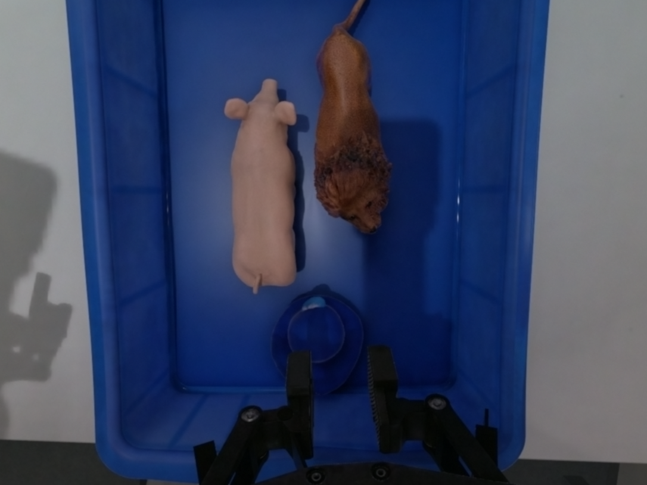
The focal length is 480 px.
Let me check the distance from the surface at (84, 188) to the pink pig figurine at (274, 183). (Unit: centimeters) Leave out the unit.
7.5
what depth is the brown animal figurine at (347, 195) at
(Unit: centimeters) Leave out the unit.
18.4
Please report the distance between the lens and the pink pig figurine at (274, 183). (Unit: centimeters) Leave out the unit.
20.8
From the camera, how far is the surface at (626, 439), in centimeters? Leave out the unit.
27.4
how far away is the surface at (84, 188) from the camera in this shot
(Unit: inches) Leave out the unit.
7.3
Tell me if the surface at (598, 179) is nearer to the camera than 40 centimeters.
Yes.
